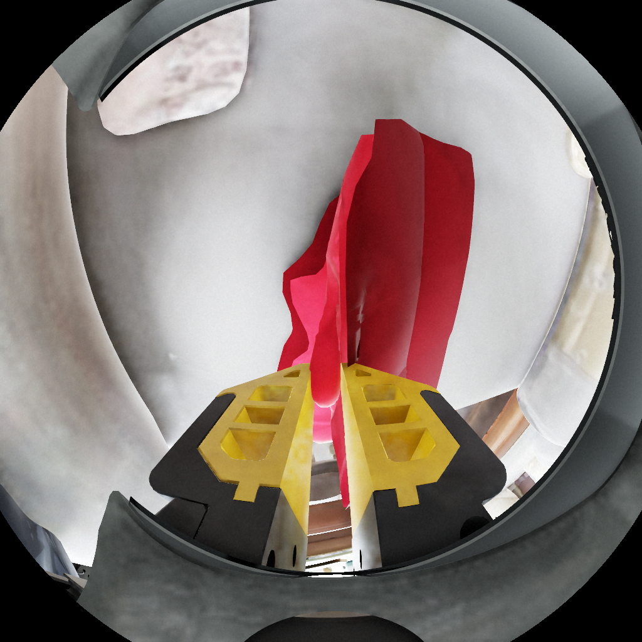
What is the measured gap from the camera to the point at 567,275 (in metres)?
0.219

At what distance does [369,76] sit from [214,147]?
9.7 cm

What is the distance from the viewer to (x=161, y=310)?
141mm

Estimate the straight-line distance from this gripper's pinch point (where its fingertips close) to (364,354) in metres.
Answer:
0.017

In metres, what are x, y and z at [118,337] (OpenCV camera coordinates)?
(-0.142, 0.012, 0.141)

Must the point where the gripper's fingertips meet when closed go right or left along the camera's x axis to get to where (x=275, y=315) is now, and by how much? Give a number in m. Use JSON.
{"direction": "left", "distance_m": 0.031}

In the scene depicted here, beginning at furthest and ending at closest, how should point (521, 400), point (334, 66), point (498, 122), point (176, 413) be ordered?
point (521, 400)
point (176, 413)
point (498, 122)
point (334, 66)

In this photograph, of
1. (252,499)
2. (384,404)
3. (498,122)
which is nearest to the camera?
(252,499)

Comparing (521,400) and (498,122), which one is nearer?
(498,122)

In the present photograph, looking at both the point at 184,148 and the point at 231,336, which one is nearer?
the point at 184,148

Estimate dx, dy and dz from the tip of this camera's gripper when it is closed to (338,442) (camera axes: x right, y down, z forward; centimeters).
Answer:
(0.8, 5.0, 3.9)

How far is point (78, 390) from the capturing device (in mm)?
71

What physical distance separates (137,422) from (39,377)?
7.9 cm

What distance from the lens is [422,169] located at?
0.091 metres

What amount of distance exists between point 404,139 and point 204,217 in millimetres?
106

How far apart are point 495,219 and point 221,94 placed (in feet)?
0.668

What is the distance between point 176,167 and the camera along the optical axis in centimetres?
10.4

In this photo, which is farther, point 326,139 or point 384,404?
point 326,139

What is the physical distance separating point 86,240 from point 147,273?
0.163 feet

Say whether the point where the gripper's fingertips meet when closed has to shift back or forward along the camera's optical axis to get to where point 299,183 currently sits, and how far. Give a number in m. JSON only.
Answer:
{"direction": "forward", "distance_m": 0.027}

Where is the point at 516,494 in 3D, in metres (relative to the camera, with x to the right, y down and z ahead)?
(1.263, 1.118, 1.039)

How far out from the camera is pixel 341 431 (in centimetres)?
14.4

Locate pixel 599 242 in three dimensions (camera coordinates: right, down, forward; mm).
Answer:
(320, -90, 159)

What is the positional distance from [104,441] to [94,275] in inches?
4.01

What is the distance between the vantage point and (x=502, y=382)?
28.6 centimetres

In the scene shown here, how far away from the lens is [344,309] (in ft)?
0.362

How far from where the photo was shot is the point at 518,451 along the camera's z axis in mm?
652
